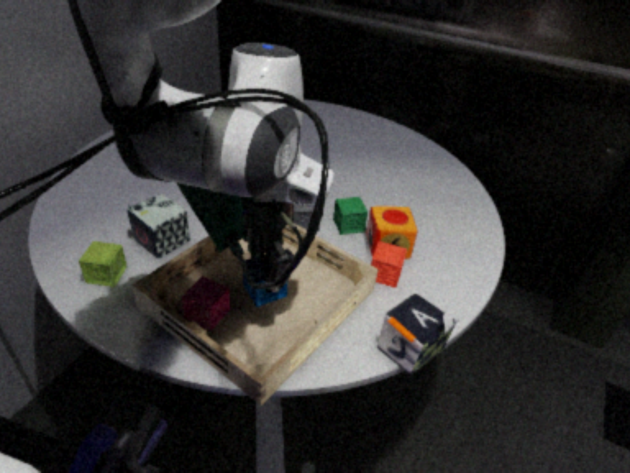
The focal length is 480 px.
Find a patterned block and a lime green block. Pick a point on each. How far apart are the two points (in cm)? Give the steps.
Patterned block: pixel (386, 224), depth ≈ 88.8 cm
Lime green block: pixel (102, 270), depth ≈ 81.4 cm
Offset across the image ≈ 50.3 cm
Depth offset = 88.8 − 81.4 = 7.4 cm
Distance = √(offset across the image² + depth offset²) = √(50.3² + 7.4²) = 50.8 cm
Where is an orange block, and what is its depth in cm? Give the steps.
Location: (389, 261)
Opposite edges: (381, 283), (392, 244)
Apparent size = √((392 − 381)² + (283 − 244)²) = 41 px
Real size ≈ 7.5 cm
Depth = focal length × real size / apparent size = 480 × 7.5 / 41 = 87.8 cm
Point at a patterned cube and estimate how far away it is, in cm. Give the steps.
Location: (158, 214)
Opposite edges: (150, 199), (170, 251)
Apparent size = √((170 − 150)² + (251 − 199)²) = 56 px
Real size ≈ 10.5 cm
Depth = focal length × real size / apparent size = 480 × 10.5 / 56 = 90.0 cm
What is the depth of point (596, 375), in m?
1.64
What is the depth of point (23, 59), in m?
1.06
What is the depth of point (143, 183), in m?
1.08
